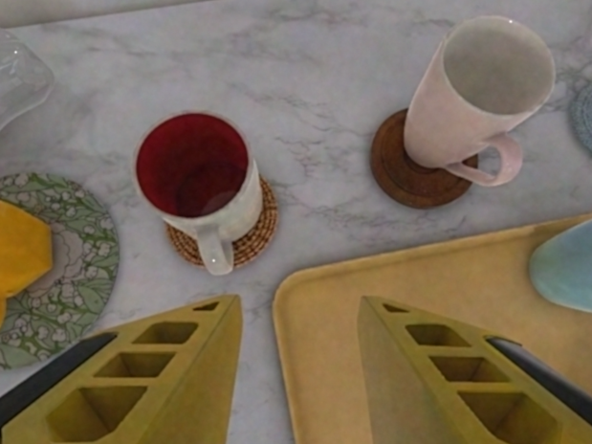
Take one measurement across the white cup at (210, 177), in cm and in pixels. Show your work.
True size ≈ 8.0 cm
Edge pixels: (166, 221), (248, 141)
Apparent size = √((248 − 166)² + (221 − 141)²) = 115 px
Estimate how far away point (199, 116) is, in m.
0.22
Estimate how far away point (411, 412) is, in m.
0.05
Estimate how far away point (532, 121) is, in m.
0.32
